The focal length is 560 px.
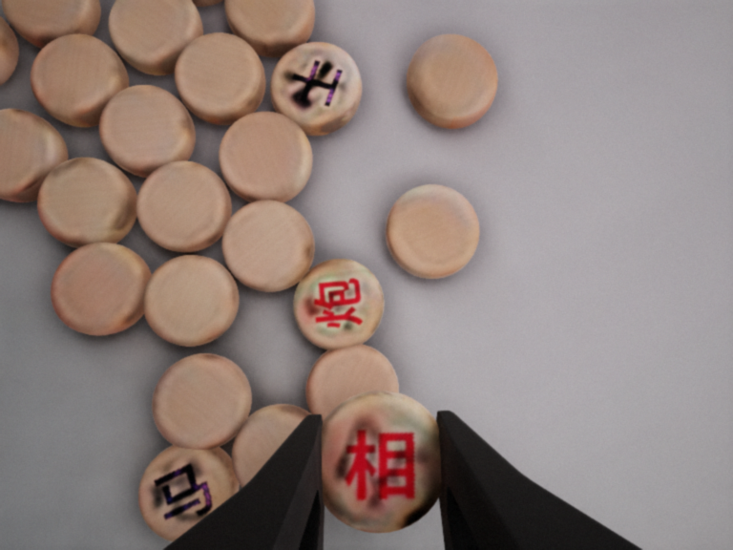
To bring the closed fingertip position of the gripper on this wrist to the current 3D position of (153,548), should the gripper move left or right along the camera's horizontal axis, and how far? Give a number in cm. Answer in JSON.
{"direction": "left", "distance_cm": 6.4}

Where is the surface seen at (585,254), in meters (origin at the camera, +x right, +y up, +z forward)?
(0.067, 0.006, 0.171)

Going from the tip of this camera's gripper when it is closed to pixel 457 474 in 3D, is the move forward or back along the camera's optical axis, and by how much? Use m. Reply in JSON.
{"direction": "back", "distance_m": 0.025}

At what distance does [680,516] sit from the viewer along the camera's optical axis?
0.162 m

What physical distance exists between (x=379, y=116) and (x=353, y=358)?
76 millimetres

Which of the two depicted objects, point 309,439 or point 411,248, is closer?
point 309,439

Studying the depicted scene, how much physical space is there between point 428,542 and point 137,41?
6.68 inches

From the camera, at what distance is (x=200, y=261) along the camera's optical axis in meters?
0.159

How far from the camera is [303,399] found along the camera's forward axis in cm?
16.5

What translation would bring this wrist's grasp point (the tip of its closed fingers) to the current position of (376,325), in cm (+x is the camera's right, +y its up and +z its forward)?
(0.0, 1.9, 4.3)

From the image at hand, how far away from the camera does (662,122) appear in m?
0.175

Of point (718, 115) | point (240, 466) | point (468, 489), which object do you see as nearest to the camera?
point (468, 489)

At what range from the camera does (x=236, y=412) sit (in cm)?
15.4

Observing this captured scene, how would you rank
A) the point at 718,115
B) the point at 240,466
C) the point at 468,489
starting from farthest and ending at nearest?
the point at 718,115, the point at 240,466, the point at 468,489

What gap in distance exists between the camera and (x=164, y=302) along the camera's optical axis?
0.516 feet

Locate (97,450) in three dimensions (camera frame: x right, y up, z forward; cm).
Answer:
(-7.8, -5.1, 16.3)

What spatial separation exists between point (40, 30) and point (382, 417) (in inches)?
6.01

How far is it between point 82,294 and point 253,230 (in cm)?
5.1

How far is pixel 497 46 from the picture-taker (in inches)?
7.00

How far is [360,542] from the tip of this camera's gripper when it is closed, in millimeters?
63

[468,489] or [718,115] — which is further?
[718,115]

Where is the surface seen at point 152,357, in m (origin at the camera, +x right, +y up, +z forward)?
(-0.064, -0.025, 0.166)

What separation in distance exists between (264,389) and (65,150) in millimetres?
94

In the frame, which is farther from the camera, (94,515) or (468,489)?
(94,515)

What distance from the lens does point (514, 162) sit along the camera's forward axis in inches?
6.83

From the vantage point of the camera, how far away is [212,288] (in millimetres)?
158

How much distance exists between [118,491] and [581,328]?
0.473 feet
